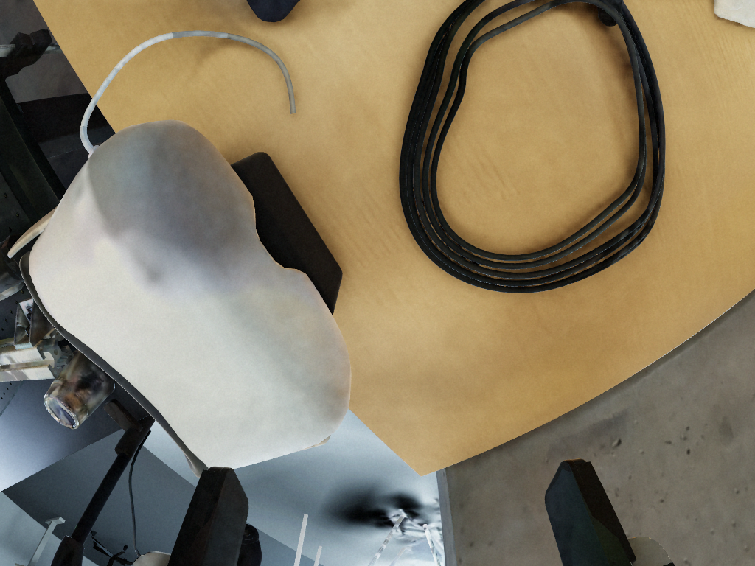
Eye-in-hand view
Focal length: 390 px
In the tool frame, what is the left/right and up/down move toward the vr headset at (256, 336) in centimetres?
It needs 5.1 centimeters to the left and 1.1 centimeters up.
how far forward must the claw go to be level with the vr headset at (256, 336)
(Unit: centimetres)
4.6 centimeters in the pointing direction.
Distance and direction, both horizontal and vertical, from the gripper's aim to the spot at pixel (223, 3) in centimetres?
Jog 11.0 centimeters to the left and 16.9 centimeters up.
